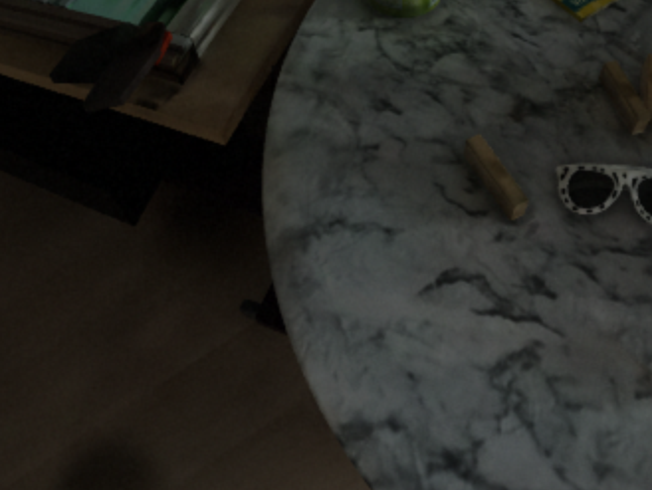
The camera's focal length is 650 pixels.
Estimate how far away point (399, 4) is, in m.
0.639
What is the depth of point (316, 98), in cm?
60.7
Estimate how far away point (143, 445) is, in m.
1.161
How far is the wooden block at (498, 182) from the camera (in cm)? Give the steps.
Physical span ≈ 8.1 cm
Edge pixels: (468, 139), (522, 215)
Span in the image = √((522 − 468)² + (215 − 139)²) = 93 px
Depth = focal length × physical span ÷ span in the image = 650 × 8.1 ÷ 93 = 56.6 cm
